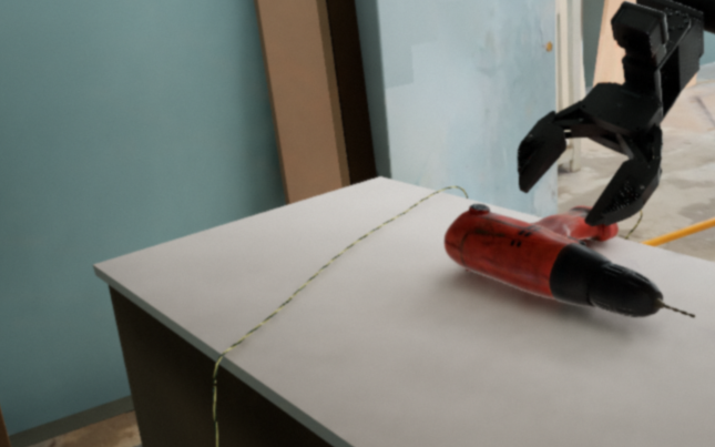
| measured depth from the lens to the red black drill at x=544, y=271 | 28 inches |
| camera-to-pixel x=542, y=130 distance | 35 inches |
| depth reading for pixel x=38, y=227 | 61 inches |
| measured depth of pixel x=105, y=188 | 63 inches |
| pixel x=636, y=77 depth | 34 inches |
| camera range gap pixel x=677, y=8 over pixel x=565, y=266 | 7 inches |
